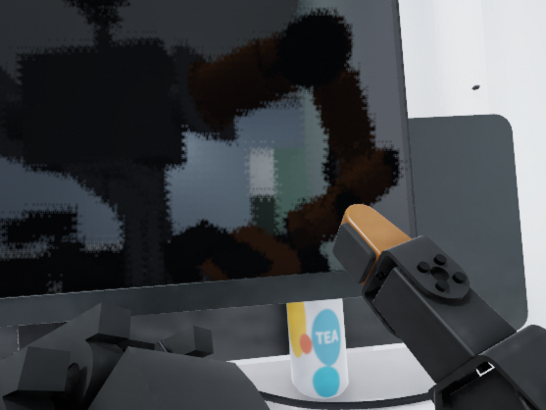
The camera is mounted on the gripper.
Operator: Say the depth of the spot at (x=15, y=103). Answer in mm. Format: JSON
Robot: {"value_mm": 193}
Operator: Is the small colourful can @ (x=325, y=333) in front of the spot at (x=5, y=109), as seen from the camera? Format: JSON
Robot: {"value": false}
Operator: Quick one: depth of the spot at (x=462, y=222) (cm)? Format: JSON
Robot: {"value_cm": 36.3}
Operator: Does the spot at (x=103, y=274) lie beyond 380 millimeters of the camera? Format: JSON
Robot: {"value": false}
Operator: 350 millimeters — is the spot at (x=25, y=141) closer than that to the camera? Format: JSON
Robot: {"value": true}
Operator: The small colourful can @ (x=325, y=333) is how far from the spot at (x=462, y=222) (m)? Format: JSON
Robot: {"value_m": 0.208}
